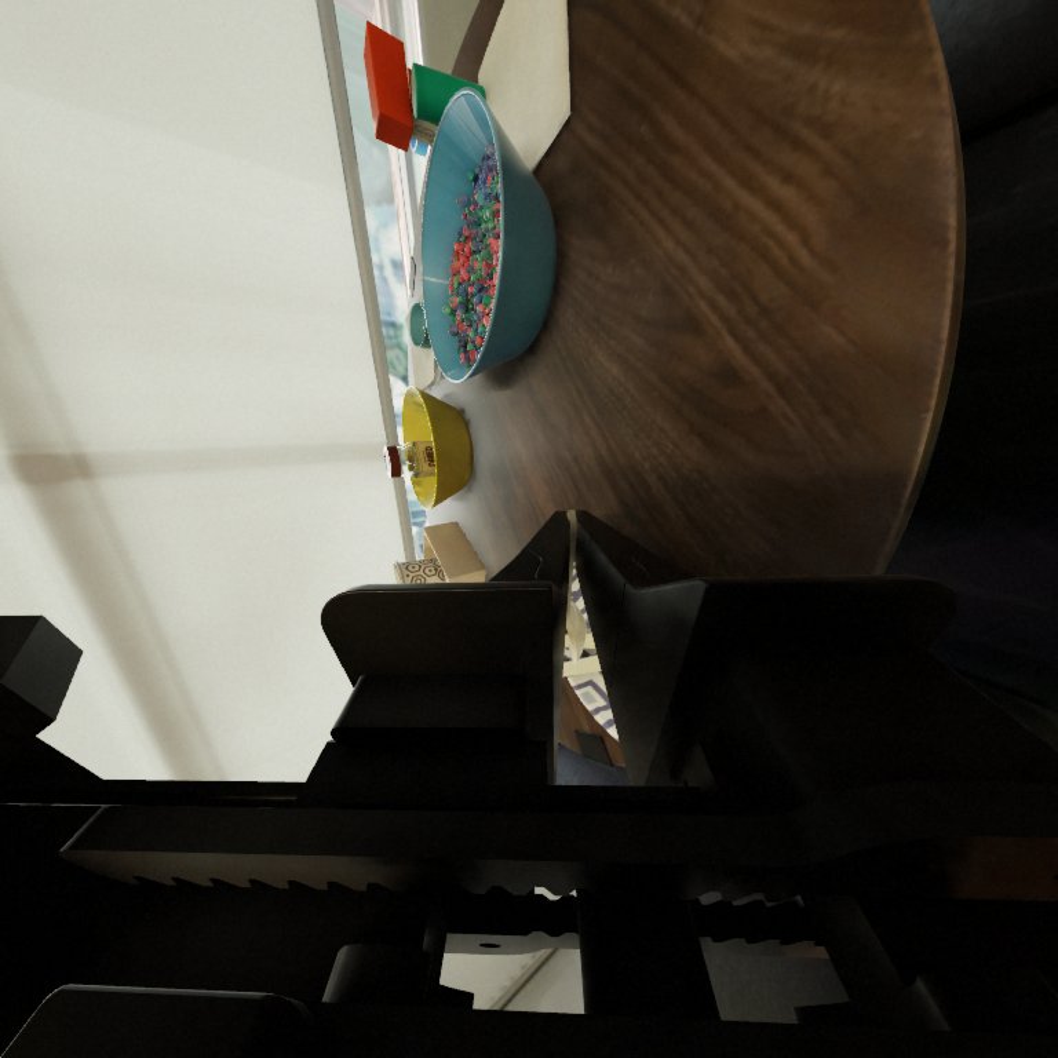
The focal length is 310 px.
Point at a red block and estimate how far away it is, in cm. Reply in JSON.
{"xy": [397, 108], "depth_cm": 27.7}
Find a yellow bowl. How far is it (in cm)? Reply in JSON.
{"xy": [449, 466], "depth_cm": 40.9}
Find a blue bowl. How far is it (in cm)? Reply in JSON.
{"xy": [451, 174], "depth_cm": 25.8}
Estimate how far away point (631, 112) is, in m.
0.18
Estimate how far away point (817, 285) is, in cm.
12.6
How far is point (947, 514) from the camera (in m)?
0.74
